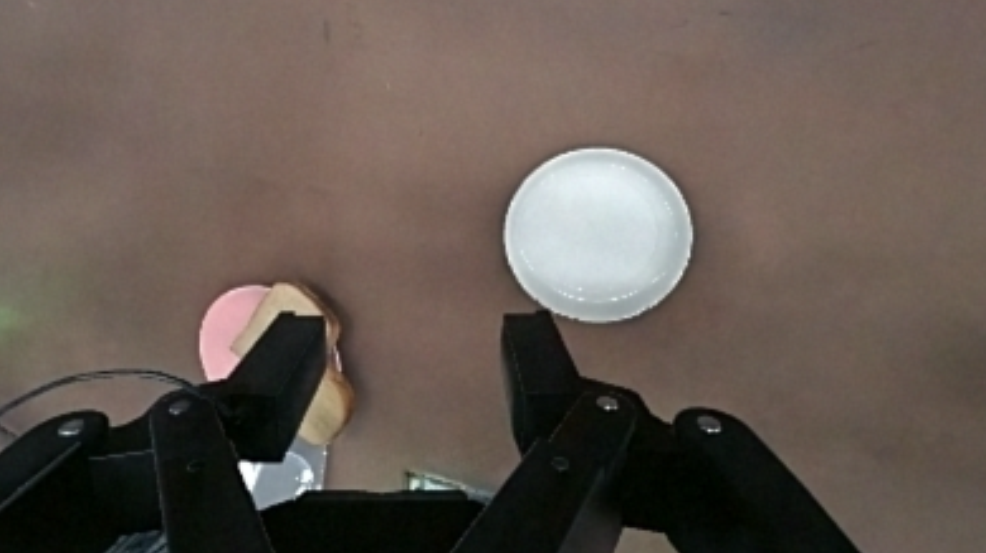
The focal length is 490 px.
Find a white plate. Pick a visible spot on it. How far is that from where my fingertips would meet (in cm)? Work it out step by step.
Where the fingertips would meet: pixel (415, 331), depth: about 17.3 cm
White plate: pixel (590, 238), depth: about 52.5 cm
Ahead = object depth - fingertip depth = 52.5 - 17.3 = 35.2 cm
Right of the fingertips: about 16.2 cm
Down from the fingertips: about -1.2 cm
Total distance = sqrt(ahead^2 + right^2 + down^2) = sqrt(35.2^2 + 16.2^2 + (-1.2)^2) = 38.8 cm
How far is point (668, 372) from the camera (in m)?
0.54
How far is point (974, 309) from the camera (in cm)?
45.8
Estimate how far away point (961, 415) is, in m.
0.48
